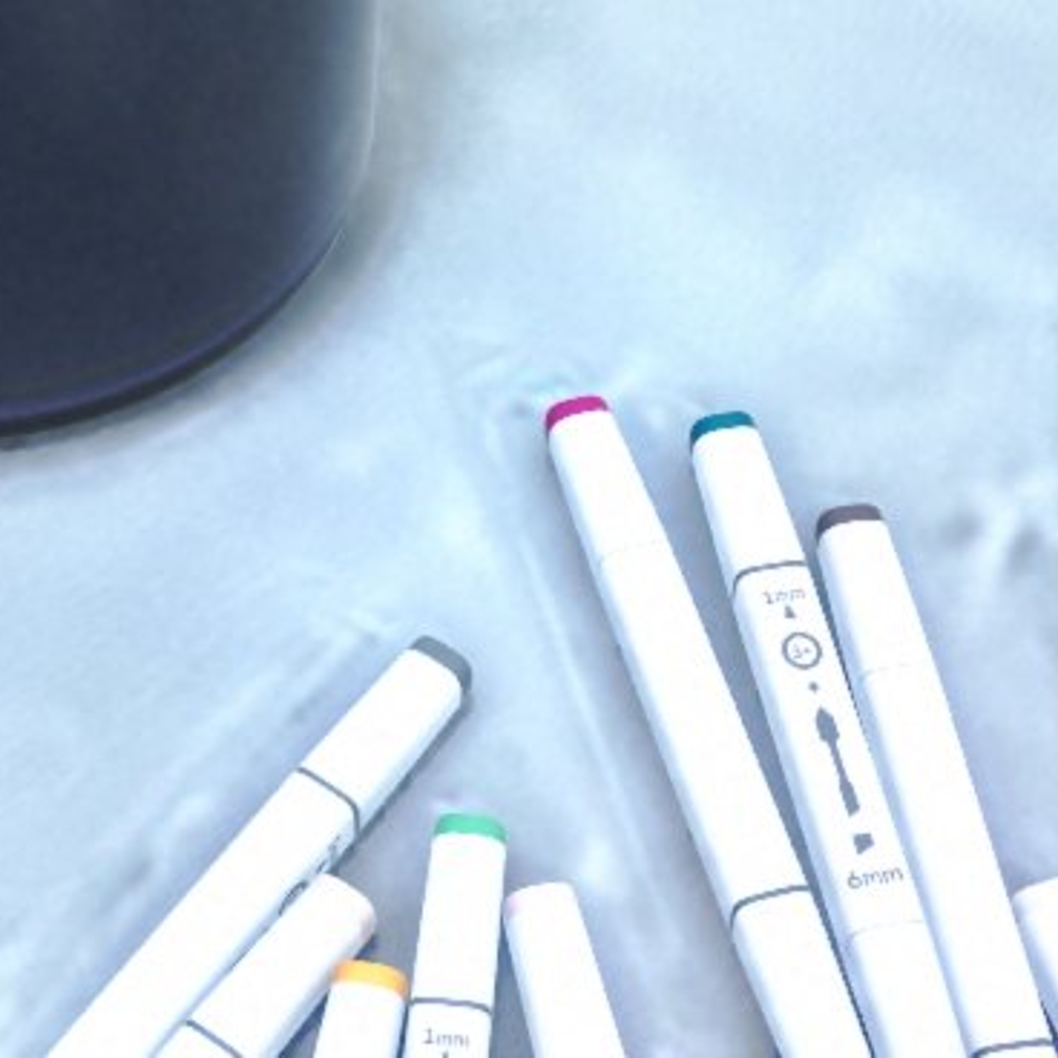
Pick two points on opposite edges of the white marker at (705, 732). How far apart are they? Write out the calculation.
Physical size ≈ 1.6 cm
Endpoints: (661, 750), (741, 718)
Apparent size = √((741 - 661)² + (750 - 718)²) = 86 px
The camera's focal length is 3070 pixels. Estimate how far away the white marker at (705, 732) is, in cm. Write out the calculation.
Depth = focal length × physical size / apparent size = 3070 × 1.6 / 86 = 57.1 cm
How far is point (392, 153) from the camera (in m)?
0.662
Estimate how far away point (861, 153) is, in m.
0.658
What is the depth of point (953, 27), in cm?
67.9
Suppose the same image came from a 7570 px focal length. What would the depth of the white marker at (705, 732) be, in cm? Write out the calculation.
Depth = focal length × physical size / apparent size = 7570 × 1.6 / 86 = 140.8 cm
